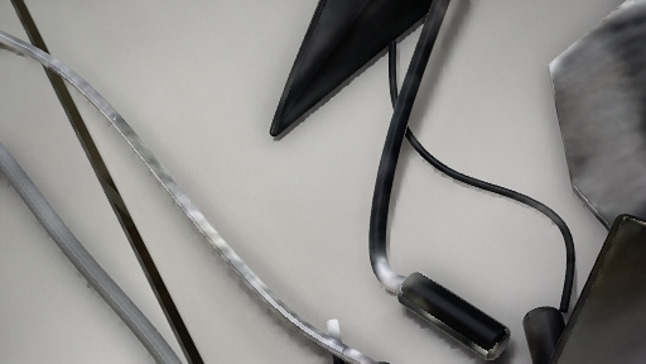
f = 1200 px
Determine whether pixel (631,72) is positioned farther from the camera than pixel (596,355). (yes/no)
Yes.
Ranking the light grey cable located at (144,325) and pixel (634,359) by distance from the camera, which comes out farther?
The light grey cable located at (144,325).
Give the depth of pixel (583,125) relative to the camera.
Approximately 0.461 m.
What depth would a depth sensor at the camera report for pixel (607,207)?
Approximately 0.444 m.
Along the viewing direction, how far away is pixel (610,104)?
Approximately 0.464 m.
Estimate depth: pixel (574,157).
Approximately 0.455 m.
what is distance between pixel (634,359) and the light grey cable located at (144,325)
Approximately 0.176 m.
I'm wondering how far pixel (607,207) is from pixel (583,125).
Approximately 0.036 m.
